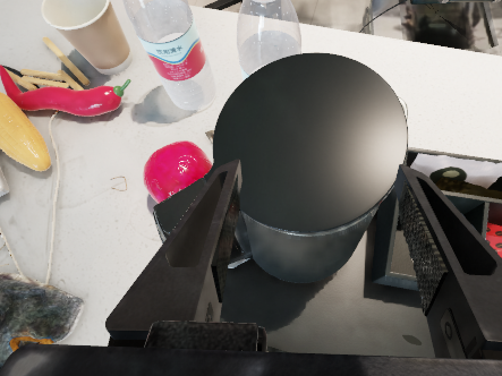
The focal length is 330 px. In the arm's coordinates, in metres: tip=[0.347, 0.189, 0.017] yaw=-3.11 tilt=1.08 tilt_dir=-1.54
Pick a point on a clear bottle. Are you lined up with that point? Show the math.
Clear bottle: pixel (160, 9)
Where the gripper would land if lowered straight down: (307, 222)
Error right in the picture ≈ -0.132 m
Error up in the picture ≈ 0.215 m
Picture right, in the arm's axes = (cos(yaw), sin(yaw)) = (cos(-3.11), sin(-3.11)) = (-1.000, -0.032)
Picture up, in the arm's axes = (-sin(yaw), cos(yaw)) = (0.032, -1.000)
Move = error right * picture right + error up * picture up = -0.132 * (-1.000, -0.032) + 0.215 * (0.032, -1.000) = (0.139, -0.211) m
Goal = tip + move = (0.347, 0.189) + (0.139, -0.211) = (0.486, -0.022) m
Distance to move = sqrt(0.139^2 + (-0.211)^2) = 0.253 m
Lined up (within 0.02 m)? 0.253 >= 0.02, so no
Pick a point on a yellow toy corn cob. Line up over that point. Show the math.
Yellow toy corn cob: pixel (2, 122)
Where the gripper would land if lowered straight down: (307, 222)
Error right in the picture ≈ -0.352 m
Error up in the picture ≈ 0.160 m
Picture right, in the arm's axes = (cos(yaw), sin(yaw)) = (cos(-3.11), sin(-3.11)) = (-1.000, -0.032)
Picture up, in the arm's axes = (-sin(yaw), cos(yaw)) = (0.032, -1.000)
Move = error right * picture right + error up * picture up = -0.352 * (-1.000, -0.032) + 0.160 * (0.032, -1.000) = (0.357, -0.149) m
Goal = tip + move = (0.347, 0.189) + (0.357, -0.149) = (0.704, 0.040) m
Distance to move = sqrt(0.357^2 + (-0.149)^2) = 0.387 m
Lined up to begin with (within 0.02 m)? 0.387 >= 0.02, so no
